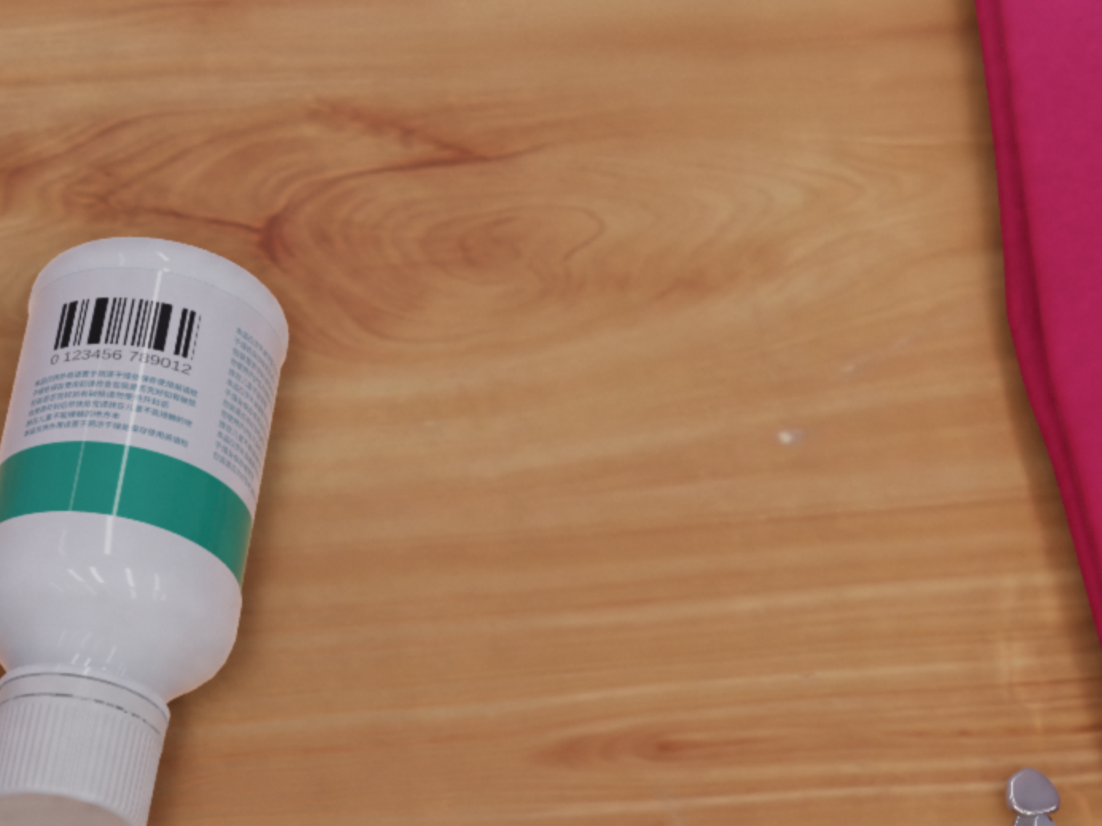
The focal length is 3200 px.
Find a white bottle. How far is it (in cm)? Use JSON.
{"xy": [171, 433], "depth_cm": 52.1}
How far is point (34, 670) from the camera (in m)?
0.511
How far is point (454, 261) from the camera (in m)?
0.591
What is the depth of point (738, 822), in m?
0.548
